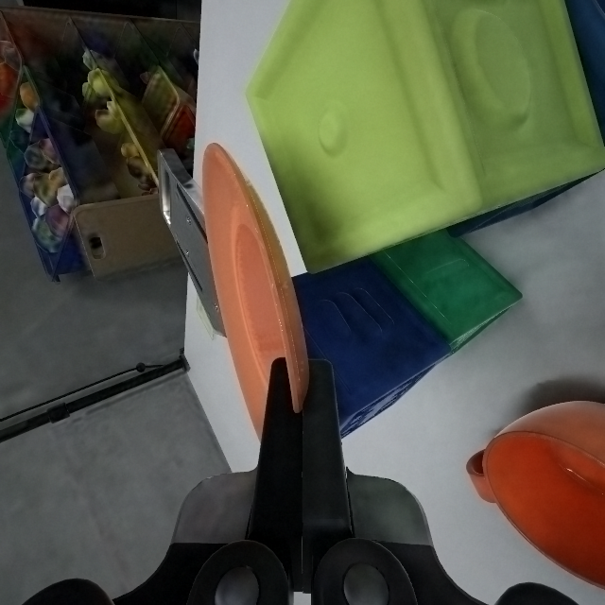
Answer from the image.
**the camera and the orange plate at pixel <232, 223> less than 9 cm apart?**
No

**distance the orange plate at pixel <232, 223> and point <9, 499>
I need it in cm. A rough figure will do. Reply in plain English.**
The distance of the orange plate at pixel <232, 223> from point <9, 499> is about 98 cm.

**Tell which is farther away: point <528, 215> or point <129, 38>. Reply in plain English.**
Out of point <528, 215> and point <129, 38>, the one further from the camera is point <129, 38>.

